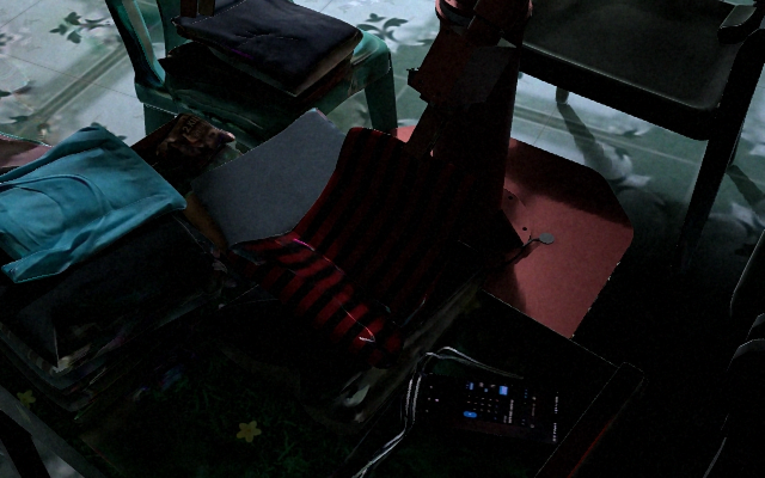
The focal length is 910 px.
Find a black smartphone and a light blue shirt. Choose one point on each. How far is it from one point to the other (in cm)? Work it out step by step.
Black smartphone: pixel (530, 426), depth ≈ 104.7 cm
Light blue shirt: pixel (98, 191), depth ≈ 107.7 cm
Gap in the image plane ≈ 57.7 cm
Depth gap = 107.7 - 104.7 = 3.0 cm
Total distance = sqrt(gap in the image plane^2 + depth gap^2) = sqrt(57.7^2 + 3.0^2) = 57.8 cm
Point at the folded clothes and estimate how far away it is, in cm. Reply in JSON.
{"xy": [105, 337], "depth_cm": 99.2}
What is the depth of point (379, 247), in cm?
109.4
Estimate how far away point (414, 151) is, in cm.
103.4
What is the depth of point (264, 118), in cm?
162.7
